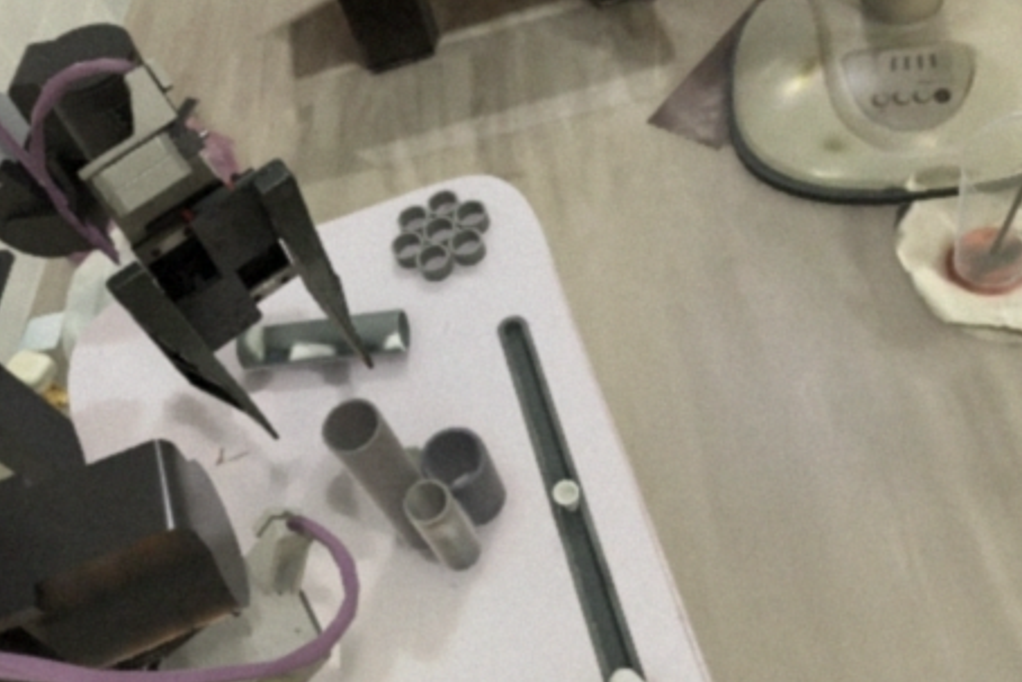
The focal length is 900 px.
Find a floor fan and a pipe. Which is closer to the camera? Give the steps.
Floor fan: pixel (901, 70), depth ≈ 90.2 cm
Pipe: pixel (381, 480), depth ≈ 48.2 cm
Compare the depths: 48.2 < 90.2
Closer to the camera: pipe
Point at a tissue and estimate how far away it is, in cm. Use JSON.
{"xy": [946, 298], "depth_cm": 82.9}
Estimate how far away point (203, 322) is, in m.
0.532
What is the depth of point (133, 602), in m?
0.293
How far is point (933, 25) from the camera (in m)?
0.918
